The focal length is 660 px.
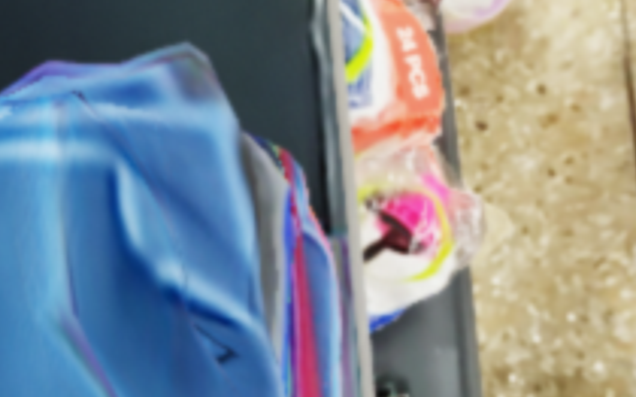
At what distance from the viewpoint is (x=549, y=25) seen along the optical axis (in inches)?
32.13

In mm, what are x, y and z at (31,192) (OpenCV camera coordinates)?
(-67, -2, 146)

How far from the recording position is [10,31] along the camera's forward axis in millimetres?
345

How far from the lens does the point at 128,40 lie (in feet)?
1.070

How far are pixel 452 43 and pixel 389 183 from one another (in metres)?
0.292

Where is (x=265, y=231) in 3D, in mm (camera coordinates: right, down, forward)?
(-13, 8, 153)

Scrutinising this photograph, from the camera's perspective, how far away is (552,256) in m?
0.771

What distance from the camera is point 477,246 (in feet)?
1.946

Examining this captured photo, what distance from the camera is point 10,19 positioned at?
34.6 cm

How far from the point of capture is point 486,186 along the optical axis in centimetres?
79.9

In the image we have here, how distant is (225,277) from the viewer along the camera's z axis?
13.1cm

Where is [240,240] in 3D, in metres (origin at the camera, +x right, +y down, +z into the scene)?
(-0.016, 0.009, 0.133)

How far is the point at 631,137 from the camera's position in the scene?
77.7cm
